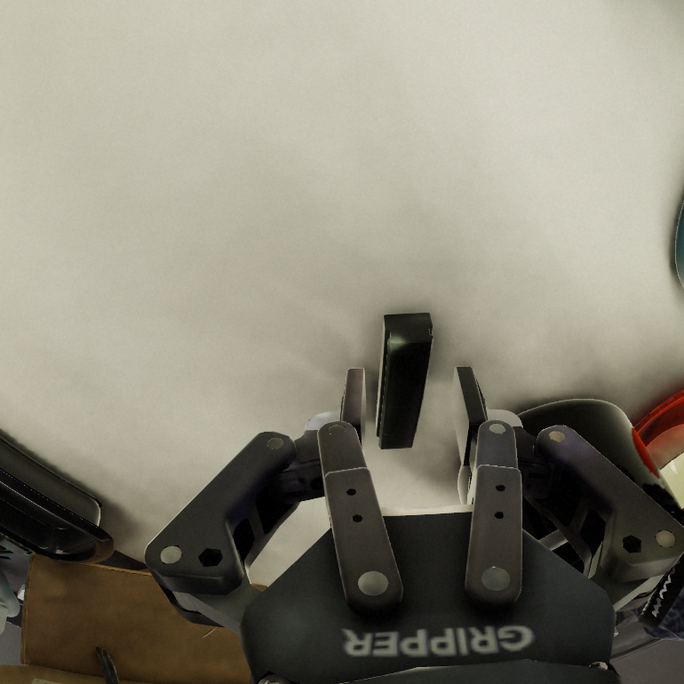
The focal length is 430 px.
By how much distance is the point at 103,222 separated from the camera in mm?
138

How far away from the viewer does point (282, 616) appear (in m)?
0.078

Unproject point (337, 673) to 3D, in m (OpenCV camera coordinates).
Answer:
(-0.003, 0.063, 0.065)

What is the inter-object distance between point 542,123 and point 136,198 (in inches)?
5.45

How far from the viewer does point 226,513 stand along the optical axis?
0.102 meters

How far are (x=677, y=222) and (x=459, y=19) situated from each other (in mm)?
121

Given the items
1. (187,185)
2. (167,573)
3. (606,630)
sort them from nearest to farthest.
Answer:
(606,630)
(167,573)
(187,185)

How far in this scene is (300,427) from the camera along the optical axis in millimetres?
211

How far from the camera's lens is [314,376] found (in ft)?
0.616

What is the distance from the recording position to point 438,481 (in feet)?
0.818

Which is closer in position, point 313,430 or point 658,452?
point 313,430

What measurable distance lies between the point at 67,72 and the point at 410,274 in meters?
0.142

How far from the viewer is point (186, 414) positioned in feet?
0.673

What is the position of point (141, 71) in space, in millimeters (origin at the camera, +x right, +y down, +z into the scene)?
(-64, -82, 104)

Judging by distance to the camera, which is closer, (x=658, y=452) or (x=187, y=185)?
(x=187, y=185)

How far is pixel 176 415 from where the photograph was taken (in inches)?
8.10

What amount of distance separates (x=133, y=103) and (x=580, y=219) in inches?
6.30
